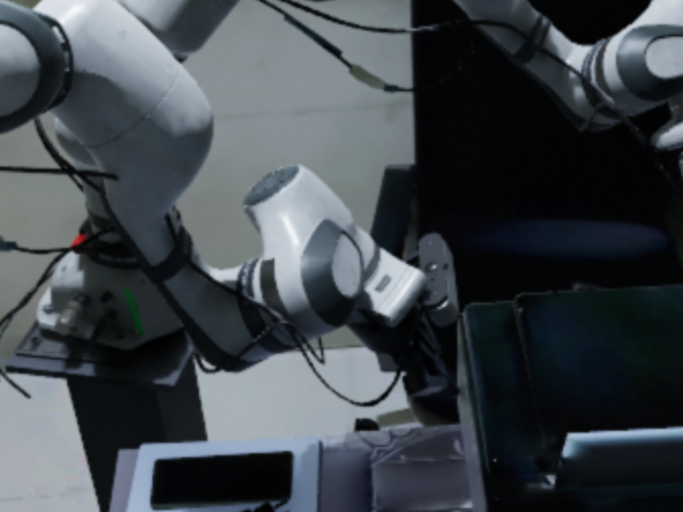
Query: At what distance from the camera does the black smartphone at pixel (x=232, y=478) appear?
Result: about 1.34 meters
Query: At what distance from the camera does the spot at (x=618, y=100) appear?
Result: about 1.33 meters
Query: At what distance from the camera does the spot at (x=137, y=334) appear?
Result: about 1.54 meters
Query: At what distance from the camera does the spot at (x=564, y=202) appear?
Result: about 2.00 meters
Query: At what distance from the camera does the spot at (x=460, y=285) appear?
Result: about 2.01 meters
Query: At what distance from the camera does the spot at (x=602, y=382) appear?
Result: about 1.20 meters
